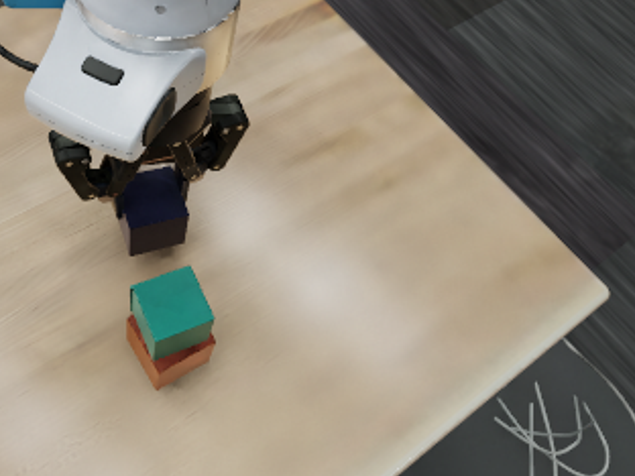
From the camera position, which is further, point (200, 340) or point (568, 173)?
point (568, 173)

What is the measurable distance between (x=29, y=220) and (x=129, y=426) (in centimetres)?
20.1

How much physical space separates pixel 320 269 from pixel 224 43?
280mm

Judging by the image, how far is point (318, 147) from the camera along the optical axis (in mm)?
636

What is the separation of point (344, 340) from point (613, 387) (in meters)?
1.471

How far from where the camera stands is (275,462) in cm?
48.0

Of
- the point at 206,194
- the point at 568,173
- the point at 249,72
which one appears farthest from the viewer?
the point at 568,173

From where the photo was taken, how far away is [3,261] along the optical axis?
0.491 m

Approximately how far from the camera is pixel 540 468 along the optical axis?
162.7cm

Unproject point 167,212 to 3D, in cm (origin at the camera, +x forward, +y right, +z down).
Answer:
(48.4, -12.0, -2.0)

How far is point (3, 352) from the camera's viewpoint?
45.7cm

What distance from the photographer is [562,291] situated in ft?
2.064

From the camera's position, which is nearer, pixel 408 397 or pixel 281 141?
pixel 408 397

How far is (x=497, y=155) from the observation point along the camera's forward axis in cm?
207.5

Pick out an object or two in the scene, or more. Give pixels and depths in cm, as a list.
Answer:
- green block (182, 326): 41.0 cm
- red block (178, 367): 45.4 cm
- dark blue block (147, 206): 48.1 cm

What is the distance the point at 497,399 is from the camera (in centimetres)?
167.3

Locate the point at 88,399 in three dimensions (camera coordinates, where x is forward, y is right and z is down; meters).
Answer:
(0.460, -0.178, 0.126)

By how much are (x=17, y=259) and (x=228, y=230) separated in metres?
0.187
